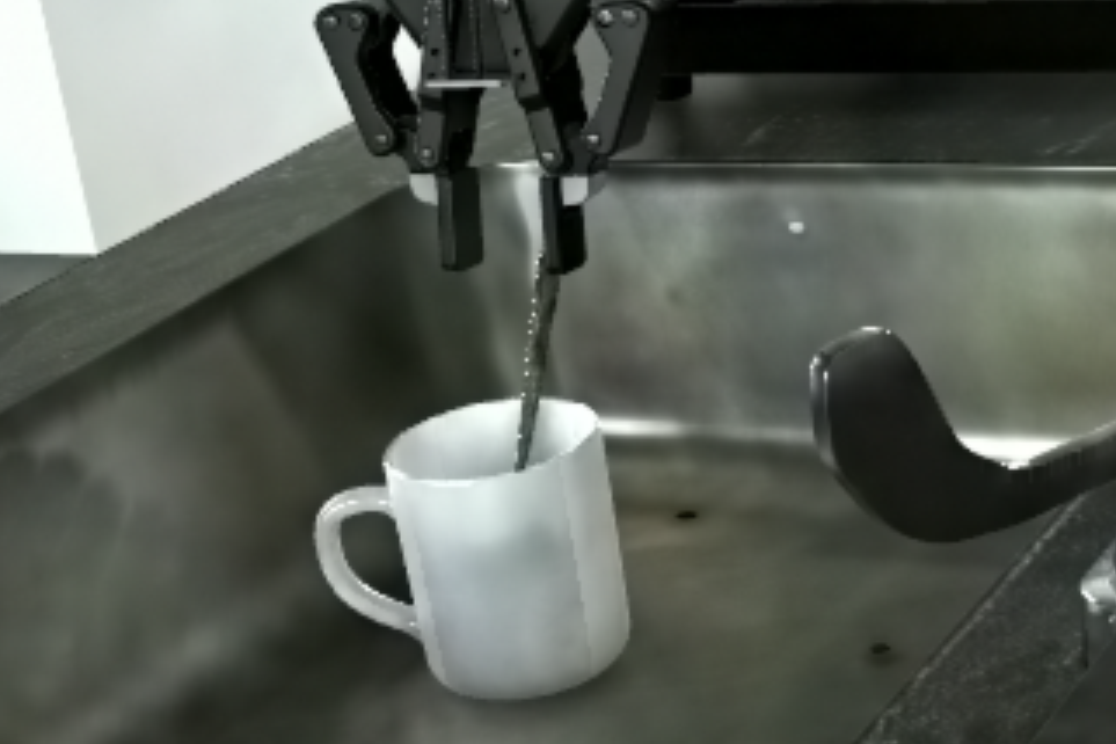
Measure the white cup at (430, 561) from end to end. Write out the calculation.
Physical size ≈ 10.9 cm
Edges: (326, 577), (618, 533)
Apparent size = √((618 − 326)² + (577 − 533)²) = 295 px
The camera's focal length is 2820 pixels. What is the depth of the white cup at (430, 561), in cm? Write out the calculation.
Distance from the camera = focal length × physical size ÷ apparent size = 2820 × 10.9 ÷ 295 = 104.2 cm
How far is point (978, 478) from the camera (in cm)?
61.0
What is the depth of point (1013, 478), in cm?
61.6
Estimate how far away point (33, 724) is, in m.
0.967
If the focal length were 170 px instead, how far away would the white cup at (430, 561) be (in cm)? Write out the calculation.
Distance from the camera = focal length × physical size ÷ apparent size = 170 × 10.9 ÷ 295 = 6.3 cm
